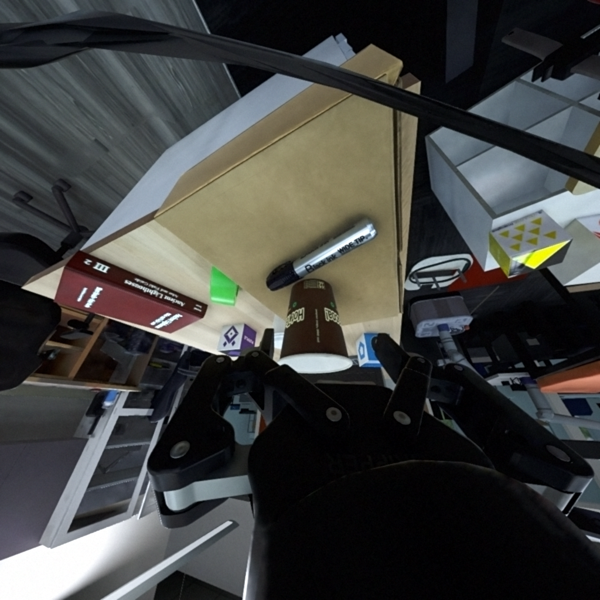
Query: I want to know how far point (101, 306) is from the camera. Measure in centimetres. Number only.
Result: 43.0
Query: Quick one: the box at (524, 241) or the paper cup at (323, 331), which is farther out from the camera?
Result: box
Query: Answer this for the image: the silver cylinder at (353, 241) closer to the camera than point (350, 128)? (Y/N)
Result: N.
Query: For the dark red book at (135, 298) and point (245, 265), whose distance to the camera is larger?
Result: dark red book at (135, 298)
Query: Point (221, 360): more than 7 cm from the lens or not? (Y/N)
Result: Y.
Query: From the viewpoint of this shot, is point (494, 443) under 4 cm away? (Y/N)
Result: N.
